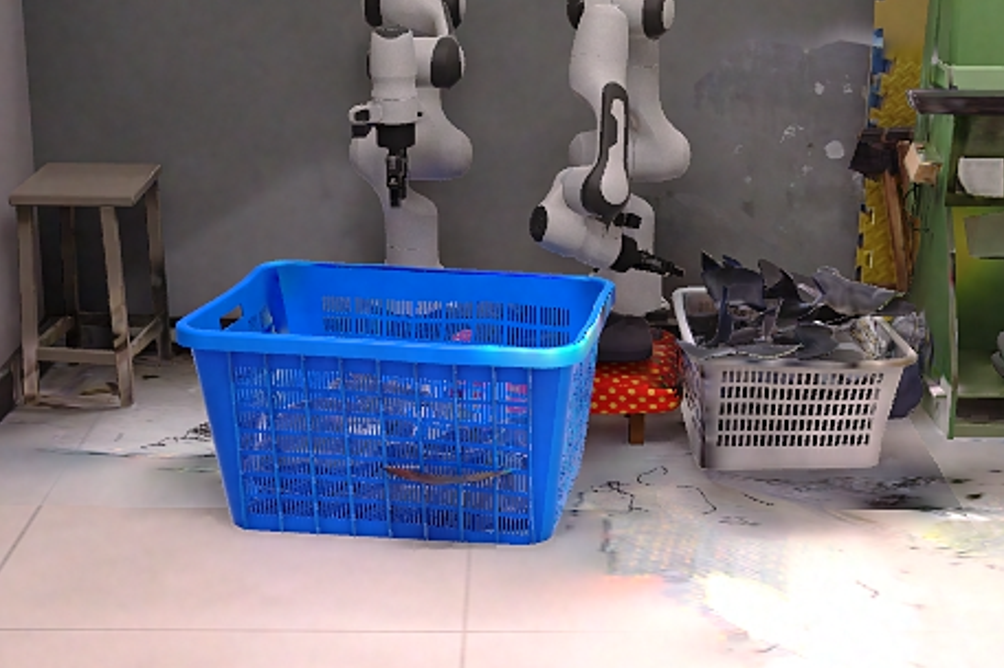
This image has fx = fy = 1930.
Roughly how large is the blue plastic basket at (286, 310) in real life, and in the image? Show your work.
Real span ~ 68.2 cm
Edges: (202, 391), (588, 412)
Span in pixels = sqrt((588 - 202)**2 + (412 - 391)**2) = 387 px
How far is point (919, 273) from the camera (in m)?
4.191
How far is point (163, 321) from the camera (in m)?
4.347
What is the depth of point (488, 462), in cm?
334.4
